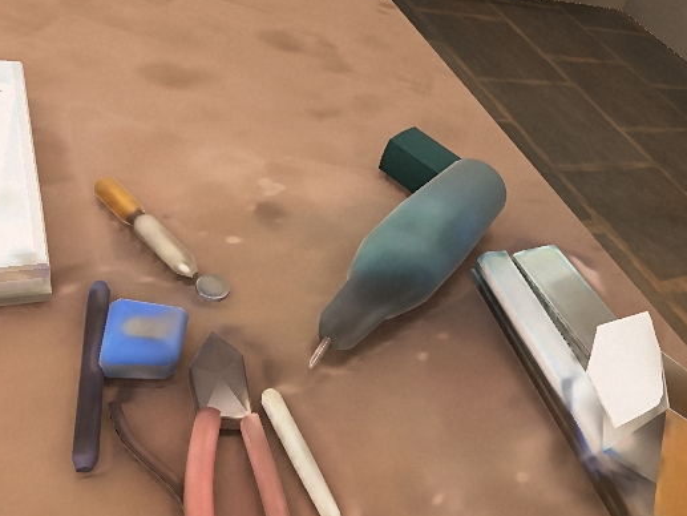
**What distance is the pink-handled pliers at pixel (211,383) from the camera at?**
404 millimetres.

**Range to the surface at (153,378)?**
Its depth is about 406 millimetres.

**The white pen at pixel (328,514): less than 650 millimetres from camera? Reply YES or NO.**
YES

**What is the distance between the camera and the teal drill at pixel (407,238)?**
I'd say 482 millimetres.

